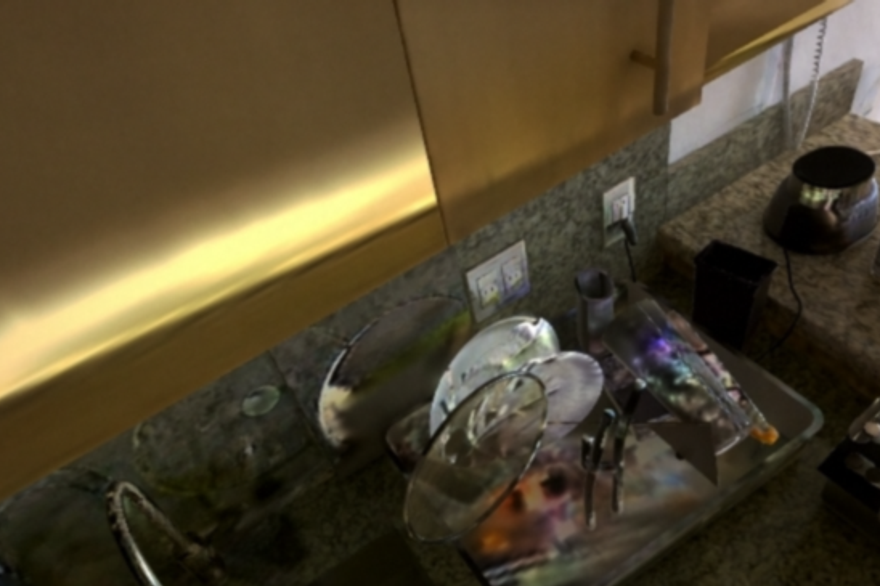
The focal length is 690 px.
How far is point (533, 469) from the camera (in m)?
1.09
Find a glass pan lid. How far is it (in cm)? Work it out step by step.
Position in the image: (493, 464)
Edges: (419, 542), (532, 374)
Apparent span = √((532 − 419)² + (542 − 374)²) = 202 px
Actual span ≈ 23.0 cm
Distance from the camera = focal length × actual span / apparent span = 690 × 23.0 / 202 = 78.6 cm
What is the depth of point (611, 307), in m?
1.08
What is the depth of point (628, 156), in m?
1.08
